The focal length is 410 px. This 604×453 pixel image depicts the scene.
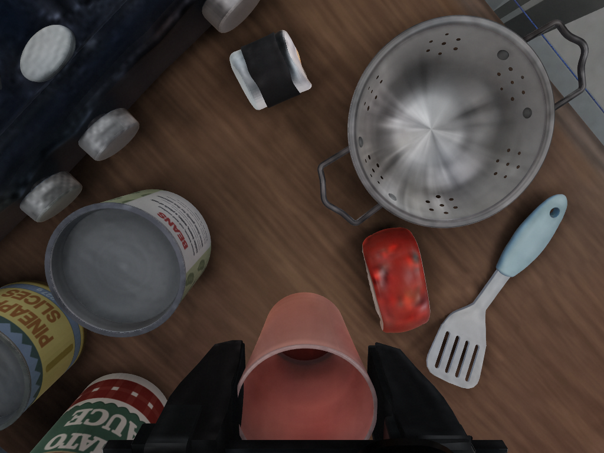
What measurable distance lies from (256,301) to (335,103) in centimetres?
12.5

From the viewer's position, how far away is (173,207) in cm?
21.3

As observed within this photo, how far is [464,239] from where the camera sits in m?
0.243

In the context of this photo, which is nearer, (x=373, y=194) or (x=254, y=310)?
(x=373, y=194)

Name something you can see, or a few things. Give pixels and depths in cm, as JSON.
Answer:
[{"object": "pink cup", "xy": [297, 342], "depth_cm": 11.6}, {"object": "silver bowl", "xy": [427, 118], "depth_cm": 22.2}, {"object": "spatula", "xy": [540, 232], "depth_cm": 22.9}]

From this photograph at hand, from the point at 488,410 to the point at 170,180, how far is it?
9.66 inches

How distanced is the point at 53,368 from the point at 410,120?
23.5cm

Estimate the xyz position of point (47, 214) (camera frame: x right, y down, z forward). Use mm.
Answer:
(-130, -6, 211)

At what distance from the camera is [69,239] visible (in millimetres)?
197

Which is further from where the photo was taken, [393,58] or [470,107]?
[470,107]

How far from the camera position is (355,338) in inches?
10.08

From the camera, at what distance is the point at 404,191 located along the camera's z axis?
21.9cm

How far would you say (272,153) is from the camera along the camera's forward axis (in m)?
0.233

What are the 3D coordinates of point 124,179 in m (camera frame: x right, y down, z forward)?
(-0.102, -0.027, 0.237)

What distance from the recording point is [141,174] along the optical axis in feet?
0.775

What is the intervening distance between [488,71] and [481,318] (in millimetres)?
141

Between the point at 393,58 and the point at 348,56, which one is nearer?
the point at 393,58

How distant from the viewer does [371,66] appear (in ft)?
0.612
